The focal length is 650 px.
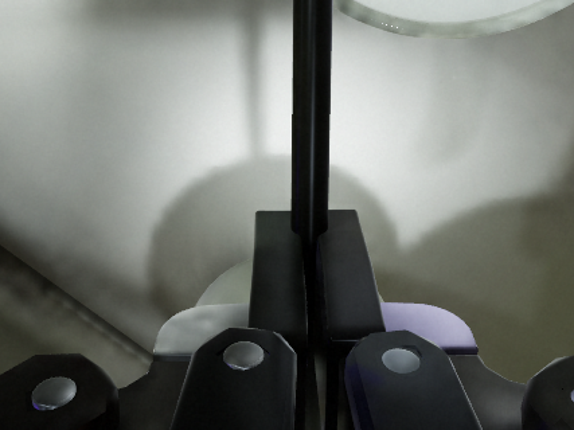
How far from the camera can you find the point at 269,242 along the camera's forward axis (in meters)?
0.100

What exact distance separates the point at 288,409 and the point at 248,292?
5.51 inches

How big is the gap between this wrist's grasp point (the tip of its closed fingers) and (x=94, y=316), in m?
0.148

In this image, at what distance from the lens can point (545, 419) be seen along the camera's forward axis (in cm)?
6.3

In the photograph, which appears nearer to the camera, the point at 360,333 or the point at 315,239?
the point at 360,333

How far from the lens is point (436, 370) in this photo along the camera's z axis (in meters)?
0.069

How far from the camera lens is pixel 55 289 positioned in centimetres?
23.4

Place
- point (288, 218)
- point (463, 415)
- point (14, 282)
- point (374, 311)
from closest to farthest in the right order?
point (463, 415) < point (374, 311) < point (288, 218) < point (14, 282)

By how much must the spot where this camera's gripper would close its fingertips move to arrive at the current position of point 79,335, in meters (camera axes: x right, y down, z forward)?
(-0.081, 0.037, 0.125)

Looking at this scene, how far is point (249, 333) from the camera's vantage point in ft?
0.243

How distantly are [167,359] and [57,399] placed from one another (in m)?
0.018

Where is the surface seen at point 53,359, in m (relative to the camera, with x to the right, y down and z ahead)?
(-0.025, 0.016, 0.070)

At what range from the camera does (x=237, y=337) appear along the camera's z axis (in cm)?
7.4

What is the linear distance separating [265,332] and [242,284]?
13.7cm

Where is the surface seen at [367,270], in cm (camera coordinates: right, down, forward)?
(1.1, 0.8, 9.2)

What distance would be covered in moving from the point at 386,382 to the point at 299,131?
0.041 meters

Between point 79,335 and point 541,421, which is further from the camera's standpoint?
point 79,335

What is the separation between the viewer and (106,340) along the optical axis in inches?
9.65

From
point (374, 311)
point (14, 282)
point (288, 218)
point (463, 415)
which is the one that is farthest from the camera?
point (14, 282)

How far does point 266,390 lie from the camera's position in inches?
2.59

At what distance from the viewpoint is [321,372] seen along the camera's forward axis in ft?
0.302

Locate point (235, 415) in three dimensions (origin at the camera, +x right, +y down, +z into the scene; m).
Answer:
(-0.005, 0.019, 0.062)

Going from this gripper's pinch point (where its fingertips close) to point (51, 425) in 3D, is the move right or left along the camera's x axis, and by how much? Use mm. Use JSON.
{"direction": "left", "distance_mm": 26}

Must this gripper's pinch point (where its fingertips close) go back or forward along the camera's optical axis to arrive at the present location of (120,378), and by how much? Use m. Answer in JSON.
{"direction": "forward", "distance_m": 0.132}

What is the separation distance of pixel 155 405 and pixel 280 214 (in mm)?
45
